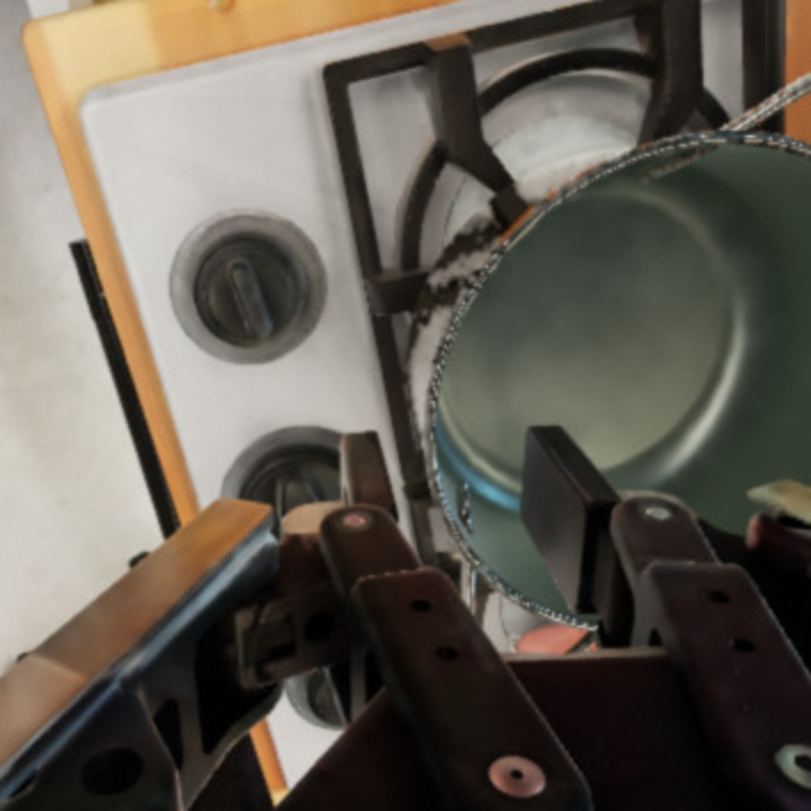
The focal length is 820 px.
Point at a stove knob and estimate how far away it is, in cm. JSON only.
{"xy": [237, 301], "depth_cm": 25.3}
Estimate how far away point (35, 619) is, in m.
0.98
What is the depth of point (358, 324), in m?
0.28
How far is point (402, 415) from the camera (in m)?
0.28
